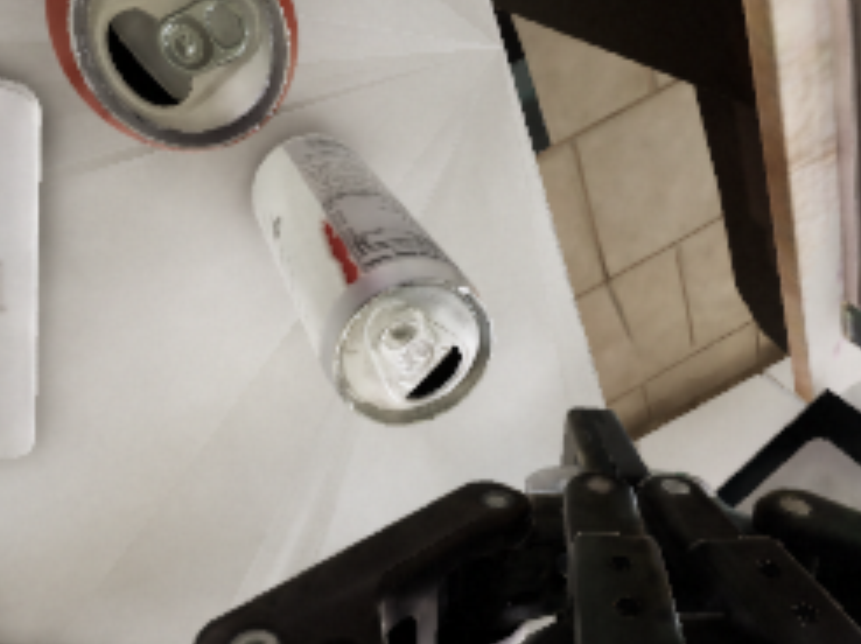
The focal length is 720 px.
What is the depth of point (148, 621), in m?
0.462
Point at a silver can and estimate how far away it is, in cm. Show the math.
Location: (351, 264)
Endpoints: (297, 311), (437, 241)
Apparent size = sqrt((437 - 297)^2 + (311 - 241)^2) = 157 px
Real size: about 5.3 cm
Distance from the camera = focal length * real size / apparent size = 720 * 5.3 / 157 = 24.3 cm
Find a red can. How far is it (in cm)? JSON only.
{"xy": [208, 43], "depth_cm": 18.9}
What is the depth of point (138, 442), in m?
0.388
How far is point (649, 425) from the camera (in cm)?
172.4
